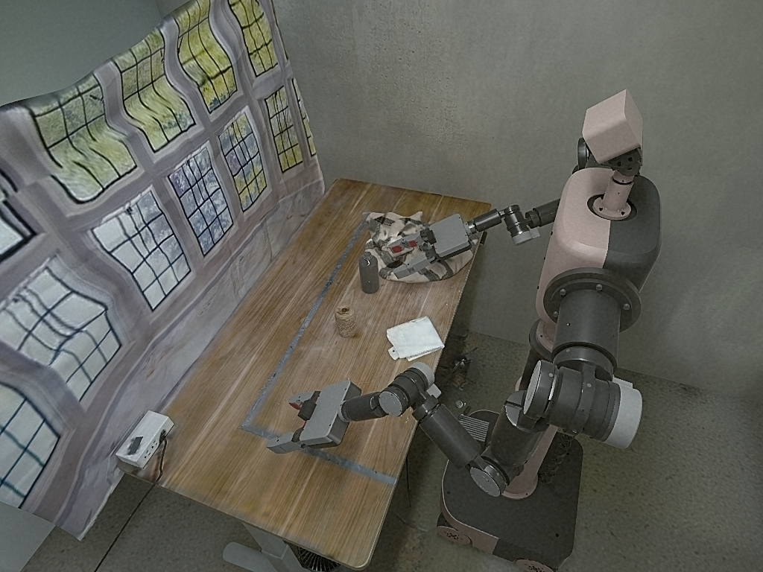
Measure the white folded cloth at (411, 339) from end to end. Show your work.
Actual size: about 16.4 cm
Endpoints: (389, 348), (435, 330)
Size in the image = sqrt((435 - 389)^2 + (348 - 330)^2) = 49 px
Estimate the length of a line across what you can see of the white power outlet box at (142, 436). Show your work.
Actual size: about 8.5 cm
Endpoints: (133, 429), (157, 448)
Size in the image = sqrt((157 - 133)^2 + (448 - 429)^2) = 31 px
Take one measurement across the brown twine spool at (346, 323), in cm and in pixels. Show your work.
Actual size: about 12.0 cm
Endpoints: (343, 303), (349, 338)
Size in the image = sqrt((349 - 343)^2 + (338 - 303)^2) = 36 px
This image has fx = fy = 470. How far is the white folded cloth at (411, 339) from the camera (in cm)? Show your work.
Depth = focal length * actual size / size in the image = 470 * 16.4 / 49 = 157.3 cm
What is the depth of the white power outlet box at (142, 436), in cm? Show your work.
Depth = focal length * actual size / size in the image = 470 * 8.5 / 31 = 128.9 cm
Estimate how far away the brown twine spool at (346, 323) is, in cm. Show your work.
Depth = focal length * actual size / size in the image = 470 * 12.0 / 36 = 156.7 cm
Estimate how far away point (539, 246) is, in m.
2.101
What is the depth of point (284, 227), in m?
1.866
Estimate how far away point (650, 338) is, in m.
2.236
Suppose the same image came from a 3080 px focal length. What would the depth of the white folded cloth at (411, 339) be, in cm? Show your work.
Depth = focal length * actual size / size in the image = 3080 * 16.4 / 49 = 1030.9 cm
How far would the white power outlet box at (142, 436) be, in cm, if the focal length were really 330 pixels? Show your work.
Depth = focal length * actual size / size in the image = 330 * 8.5 / 31 = 90.5 cm
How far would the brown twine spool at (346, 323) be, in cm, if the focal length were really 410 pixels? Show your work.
Depth = focal length * actual size / size in the image = 410 * 12.0 / 36 = 136.7 cm
